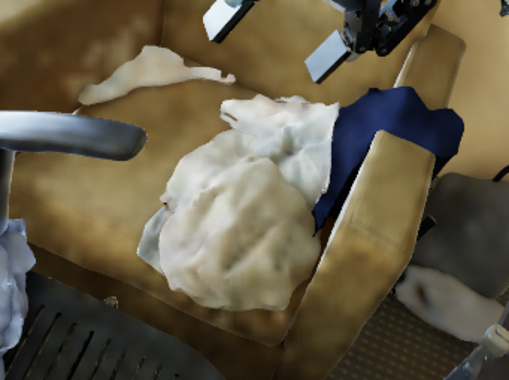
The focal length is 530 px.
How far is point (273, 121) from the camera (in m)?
1.03
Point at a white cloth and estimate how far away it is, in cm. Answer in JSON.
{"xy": [164, 61], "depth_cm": 115.4}
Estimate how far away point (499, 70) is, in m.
1.29
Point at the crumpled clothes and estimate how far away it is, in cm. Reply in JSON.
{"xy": [263, 246], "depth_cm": 79.7}
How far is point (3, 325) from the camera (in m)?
0.65
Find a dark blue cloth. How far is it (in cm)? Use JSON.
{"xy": [382, 106], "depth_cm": 93.9}
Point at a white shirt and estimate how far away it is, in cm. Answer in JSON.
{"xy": [296, 140], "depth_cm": 95.6}
